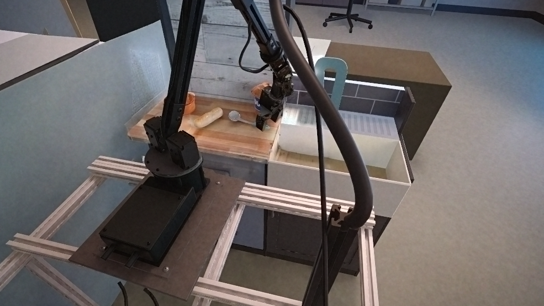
Checking the spot at pixel (x=480, y=270) against the bread at pixel (x=215, y=113), the one with less depth is the bread at pixel (x=215, y=113).
From the lens, the spot at pixel (x=186, y=0) is about 32.7 centimeters away.
The direct distance between the bread at pixel (x=215, y=113) and the spot at pixel (x=480, y=270) works out to 115.3 centimeters.
The estimated distance from the spot at pixel (x=291, y=168) to the spot at pixel (x=433, y=253) is 82.1 centimeters.
The spot at pixel (x=291, y=168) sits 62.9 centimeters from the camera.
The spot at pixel (x=309, y=271) and the spot at pixel (x=231, y=232) differ in depth, and the closer of them is the spot at pixel (x=231, y=232).
